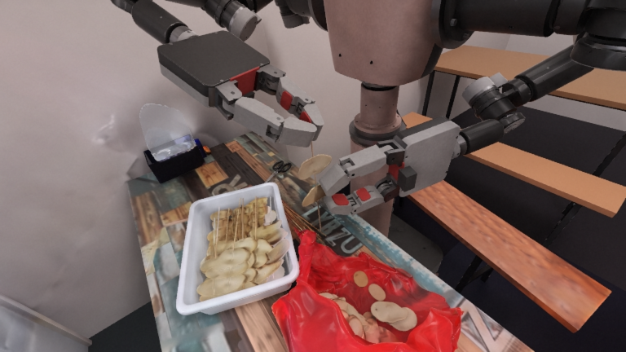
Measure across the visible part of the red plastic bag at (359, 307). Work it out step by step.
True size ~ 28.8 cm
Edge pixels: (291, 288), (459, 335)
Size in the image = sqrt((459 - 291)**2 + (335 - 288)**2) = 174 px
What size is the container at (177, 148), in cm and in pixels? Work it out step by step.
True size ~ 27.7 cm
Edge pixels: (149, 103), (181, 175)
Size in the image = sqrt((181 - 149)**2 + (175 - 103)**2) = 79 px
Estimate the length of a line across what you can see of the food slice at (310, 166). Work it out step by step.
True size ~ 6.8 cm
Edge pixels: (297, 173), (331, 157)
Size in the image = sqrt((331 - 297)**2 + (173 - 157)**2) = 38 px
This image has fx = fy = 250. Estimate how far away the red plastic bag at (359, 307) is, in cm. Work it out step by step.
Depth = focal length * true size / size in the image = 250 * 28.8 / 174 = 41.4 cm
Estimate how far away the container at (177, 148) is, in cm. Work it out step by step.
Depth = focal length * true size / size in the image = 250 * 27.7 / 79 = 87.7 cm
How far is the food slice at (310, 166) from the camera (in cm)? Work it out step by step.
Depth = focal length * true size / size in the image = 250 * 6.8 / 38 = 44.7 cm
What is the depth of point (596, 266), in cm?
122.1
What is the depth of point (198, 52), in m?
0.392
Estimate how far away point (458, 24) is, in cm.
42.7
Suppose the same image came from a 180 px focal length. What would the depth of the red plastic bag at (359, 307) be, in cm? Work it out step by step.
Depth = focal length * true size / size in the image = 180 * 28.8 / 174 = 29.8 cm
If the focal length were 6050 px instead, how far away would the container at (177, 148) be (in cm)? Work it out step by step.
Depth = focal length * true size / size in the image = 6050 * 27.7 / 79 = 2121.3 cm
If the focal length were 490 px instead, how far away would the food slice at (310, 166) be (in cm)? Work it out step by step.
Depth = focal length * true size / size in the image = 490 * 6.8 / 38 = 87.7 cm
